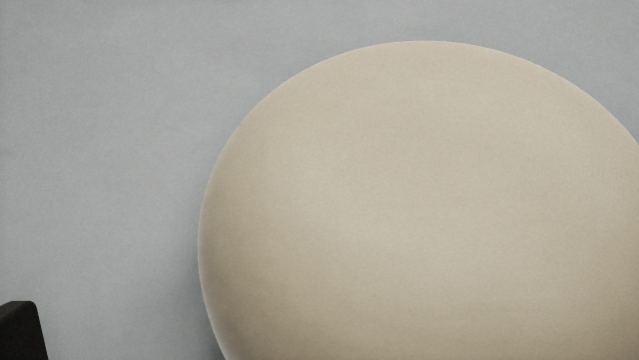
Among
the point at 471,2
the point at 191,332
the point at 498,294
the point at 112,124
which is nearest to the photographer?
the point at 498,294

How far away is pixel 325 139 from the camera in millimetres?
97

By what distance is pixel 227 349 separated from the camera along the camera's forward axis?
0.316 feet

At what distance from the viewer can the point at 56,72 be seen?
160mm

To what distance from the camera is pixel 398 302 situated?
0.084 meters

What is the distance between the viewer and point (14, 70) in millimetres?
161

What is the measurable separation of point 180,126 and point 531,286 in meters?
0.088

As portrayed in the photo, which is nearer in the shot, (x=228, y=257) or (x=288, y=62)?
(x=228, y=257)

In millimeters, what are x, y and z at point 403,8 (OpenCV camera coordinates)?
(20, -41, 172)

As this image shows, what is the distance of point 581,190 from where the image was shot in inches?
3.63

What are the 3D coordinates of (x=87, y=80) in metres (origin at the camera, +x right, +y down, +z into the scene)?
(-0.051, -0.022, 0.159)

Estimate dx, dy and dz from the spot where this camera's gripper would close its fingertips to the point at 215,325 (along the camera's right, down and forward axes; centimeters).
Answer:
(-2.9, -0.1, 0.6)

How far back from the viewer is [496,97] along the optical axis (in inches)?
3.99

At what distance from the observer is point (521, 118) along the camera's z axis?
99 millimetres

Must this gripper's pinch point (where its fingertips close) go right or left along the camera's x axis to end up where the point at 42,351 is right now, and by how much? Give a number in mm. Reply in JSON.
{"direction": "left", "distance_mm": 49}

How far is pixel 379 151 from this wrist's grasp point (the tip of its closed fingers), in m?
0.025

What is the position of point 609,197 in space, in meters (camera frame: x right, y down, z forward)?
(0.037, 0.002, 0.093)

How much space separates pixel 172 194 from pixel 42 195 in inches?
0.99

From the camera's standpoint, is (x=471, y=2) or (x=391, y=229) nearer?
(x=391, y=229)

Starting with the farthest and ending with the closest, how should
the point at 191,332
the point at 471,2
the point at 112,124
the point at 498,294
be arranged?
the point at 471,2 → the point at 112,124 → the point at 191,332 → the point at 498,294

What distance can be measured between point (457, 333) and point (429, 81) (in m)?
0.038

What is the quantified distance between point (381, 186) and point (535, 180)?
2.0 cm

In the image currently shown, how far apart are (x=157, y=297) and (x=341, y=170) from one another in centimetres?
5.1

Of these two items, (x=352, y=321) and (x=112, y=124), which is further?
(x=112, y=124)

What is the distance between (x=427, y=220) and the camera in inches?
3.49
